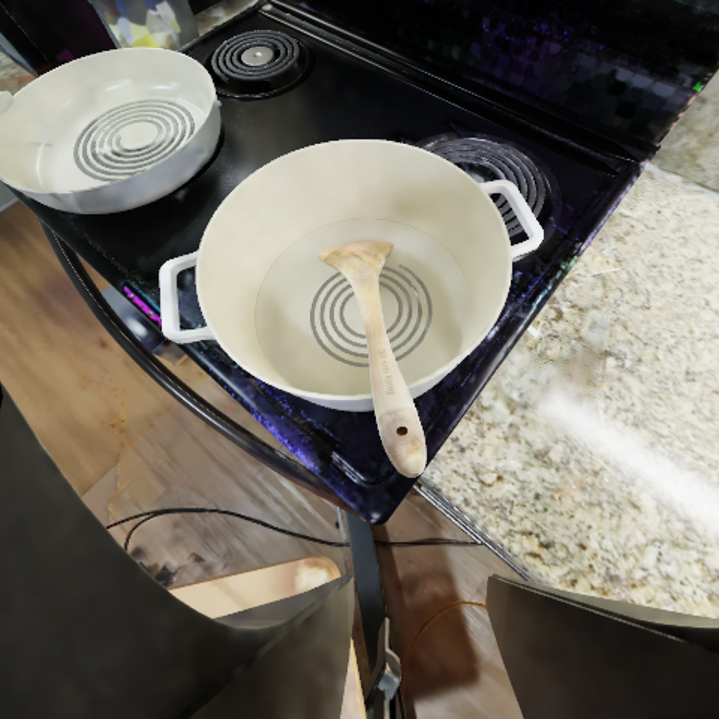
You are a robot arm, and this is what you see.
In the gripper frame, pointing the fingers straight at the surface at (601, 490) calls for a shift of 22.4 cm right and 12.6 cm down.
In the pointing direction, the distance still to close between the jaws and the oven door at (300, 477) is 24.7 cm.
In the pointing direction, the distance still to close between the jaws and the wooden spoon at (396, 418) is 7.5 cm.
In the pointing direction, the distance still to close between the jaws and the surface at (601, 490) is 22.5 cm.
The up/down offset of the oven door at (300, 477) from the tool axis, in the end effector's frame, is 12.4 cm down.
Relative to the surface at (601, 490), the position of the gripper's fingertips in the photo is lower.
